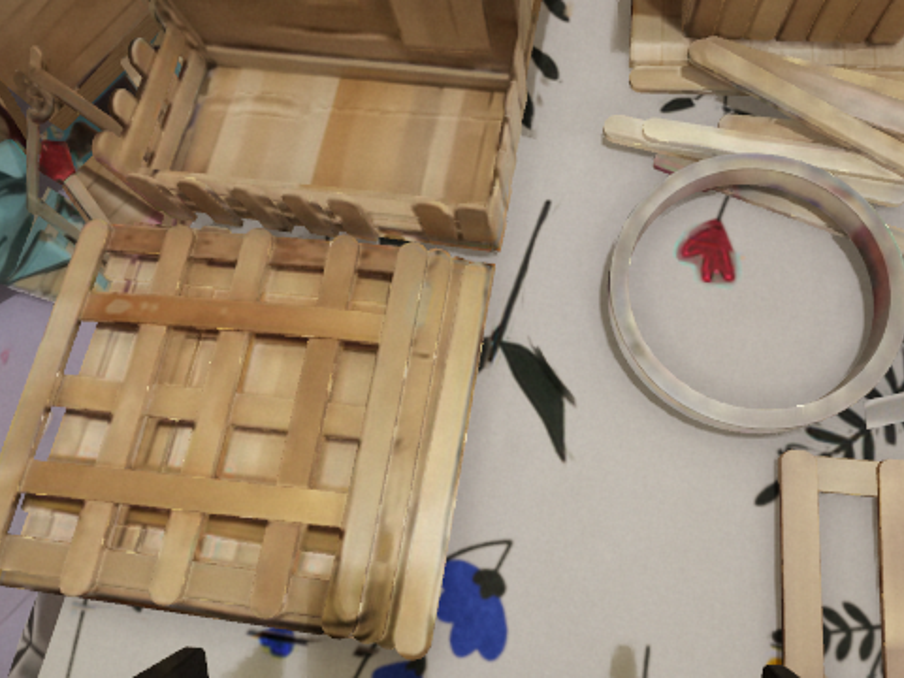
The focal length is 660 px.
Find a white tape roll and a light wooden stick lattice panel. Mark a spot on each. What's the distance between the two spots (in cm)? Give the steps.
White tape roll: at (880, 262), depth ≈ 18.3 cm
Light wooden stick lattice panel: at (799, 558), depth ≈ 16.8 cm
Offset across the image ≈ 8.3 cm
Depth offset = 18.3 − 16.8 = 1.5 cm
Total distance = √(offset across the image² + depth offset²) = √(8.3² + 1.5²) = 8.4 cm
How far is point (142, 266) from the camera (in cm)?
20.5
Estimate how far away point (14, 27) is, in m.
0.349
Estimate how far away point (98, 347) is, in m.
0.201
